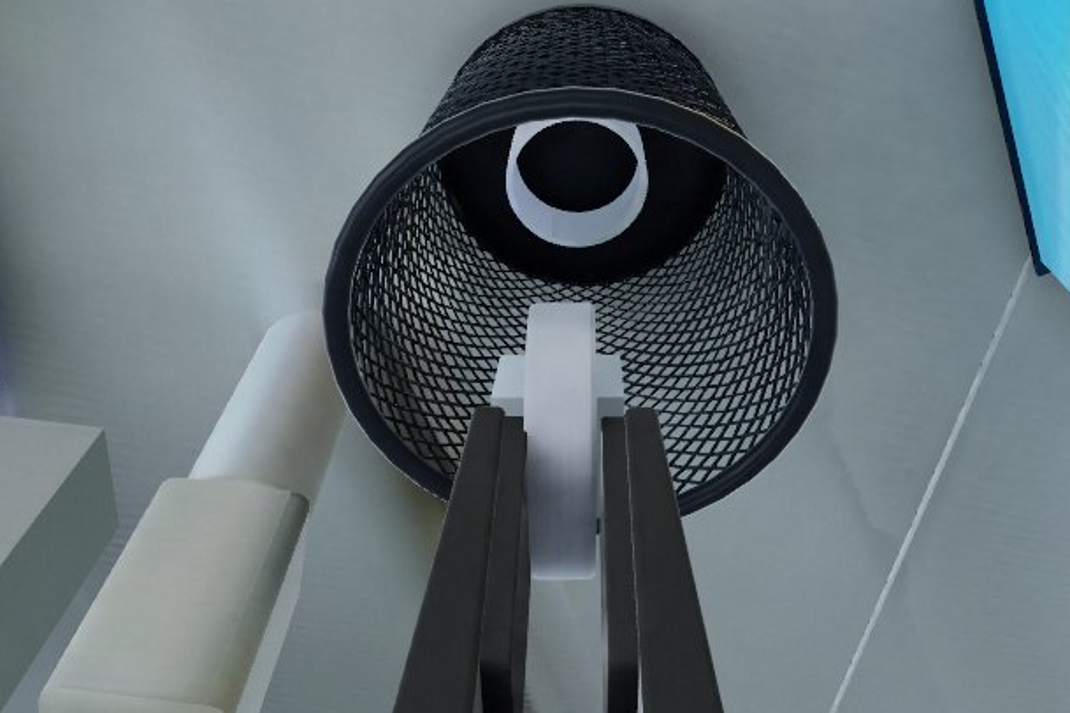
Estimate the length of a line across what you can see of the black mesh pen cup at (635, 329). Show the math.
Physical size ≈ 8.9 cm
Edge pixels: (403, 147), (785, 448)
Size in pixels = √((785 - 403)² + (448 - 147)²) = 486 px
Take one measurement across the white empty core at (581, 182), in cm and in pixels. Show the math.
Physical size ≈ 3.4 cm
Edge pixels: (506, 182), (647, 182)
Size in pixels = 647 - 506 = 141 px
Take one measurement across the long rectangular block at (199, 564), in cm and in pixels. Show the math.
Physical size ≈ 3.8 cm
Edge pixels: (129, 540), (298, 598)
Size in pixels = √((298 - 129)² + (598 - 540)²) = 179 px
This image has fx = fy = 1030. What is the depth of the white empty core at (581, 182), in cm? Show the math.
Depth = focal length · physical size / size in pixels = 1030 · 3.4 / 141 = 24.8 cm
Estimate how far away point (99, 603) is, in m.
0.190
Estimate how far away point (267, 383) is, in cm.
25.9
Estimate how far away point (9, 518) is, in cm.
18.7
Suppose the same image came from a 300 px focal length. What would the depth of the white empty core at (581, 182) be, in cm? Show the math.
Depth = focal length · physical size / size in pixels = 300 · 3.4 / 141 = 7.2 cm
